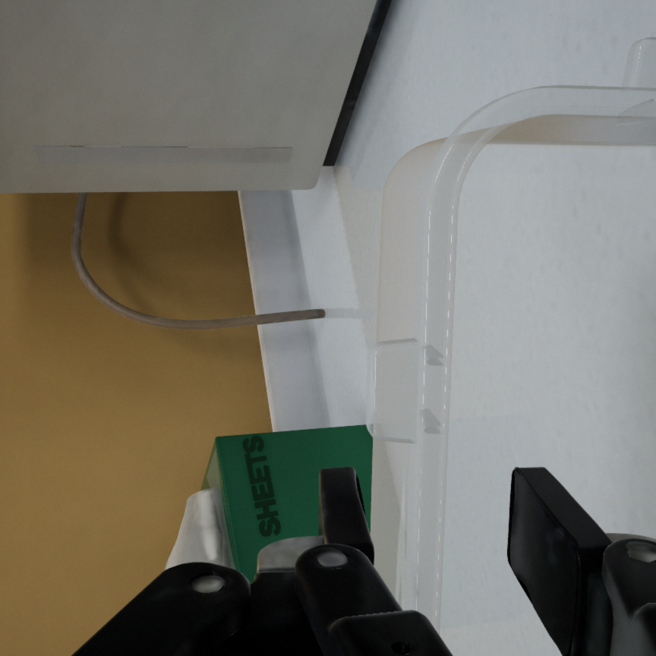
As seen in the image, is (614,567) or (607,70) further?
(607,70)

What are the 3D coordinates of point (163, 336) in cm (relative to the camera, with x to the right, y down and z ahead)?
(-14.3, 0.8, 70.5)

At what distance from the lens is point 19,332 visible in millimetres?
678

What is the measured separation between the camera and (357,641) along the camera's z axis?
0.093m

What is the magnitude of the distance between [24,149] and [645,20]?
40.9cm

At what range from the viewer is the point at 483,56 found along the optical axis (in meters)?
0.389

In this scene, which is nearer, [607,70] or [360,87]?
[607,70]

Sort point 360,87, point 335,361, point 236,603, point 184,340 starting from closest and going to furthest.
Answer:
1. point 236,603
2. point 360,87
3. point 335,361
4. point 184,340

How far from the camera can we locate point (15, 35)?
0.461 m

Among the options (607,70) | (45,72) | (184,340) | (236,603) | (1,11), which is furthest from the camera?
(184,340)

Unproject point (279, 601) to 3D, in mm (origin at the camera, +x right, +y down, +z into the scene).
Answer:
(-7, 40, 118)

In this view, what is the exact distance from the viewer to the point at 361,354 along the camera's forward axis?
590mm

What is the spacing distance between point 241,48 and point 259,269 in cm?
27.0

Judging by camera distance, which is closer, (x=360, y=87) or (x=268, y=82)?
(x=268, y=82)

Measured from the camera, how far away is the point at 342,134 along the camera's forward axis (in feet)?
1.980

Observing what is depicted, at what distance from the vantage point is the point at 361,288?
583mm

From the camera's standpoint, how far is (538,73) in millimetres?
342

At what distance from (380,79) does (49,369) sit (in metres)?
0.357

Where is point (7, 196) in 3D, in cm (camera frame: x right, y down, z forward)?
(-29.2, -12.0, 73.7)

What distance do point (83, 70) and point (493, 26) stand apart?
252 millimetres

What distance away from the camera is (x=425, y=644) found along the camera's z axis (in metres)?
0.092

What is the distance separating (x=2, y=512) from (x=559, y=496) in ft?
1.808

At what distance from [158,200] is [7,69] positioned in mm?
292
